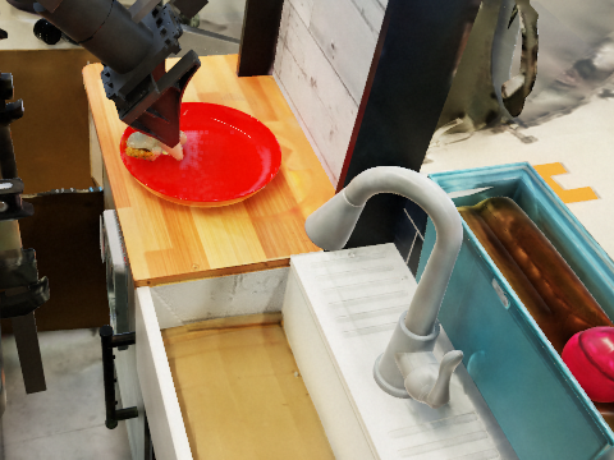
Find the depth of the grey tap at <449, 233>. [millimetres] Answer: 553
Find the depth of point <488, 428>. [millimetres] Answer: 661
Find the depth of point <49, 260>. [millimetres] Answer: 1192
Find the depth of the red radish at <594, 357>. [millimetres] Answer: 527
Find the depth of point <77, 115>. [millimetres] Answer: 1464
Find the depth of point <596, 431>. [millimetres] Answer: 487
Which one is farther, camera-wise: point <88, 455> or point <265, 148>? Answer: point <88, 455>
